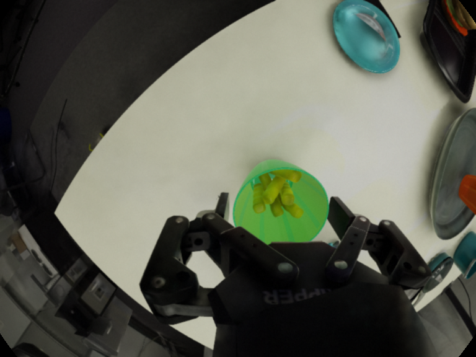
From what the wrist cam shows, up or down to be dead-on the small teal plate at x=365, y=23? Up.
Q: lateral offset of the small teal plate at x=365, y=23 from the end effector's fingertips. Measure in centimeters. Right: 11.5 centimeters.
Needed: the hand-frame displacement taking the fingertips to point x=260, y=61. Measure in centimeters. Left: 1.6 centimeters / up: 12.9 centimeters / forward: 5.6 centimeters.
Q: lateral offset of point x=330, y=88 from the end effector's fingertips. Measure in centimeters. Right: 6.4 centimeters.
would 9.7 centimeters of forward travel leave the gripper short of point x=418, y=242
Return a boolean. False
You're looking through the wrist camera. How would you move to aim straight at point x=418, y=242, in centimeters? Right: 31.2 centimeters / down: 12.8 centimeters.
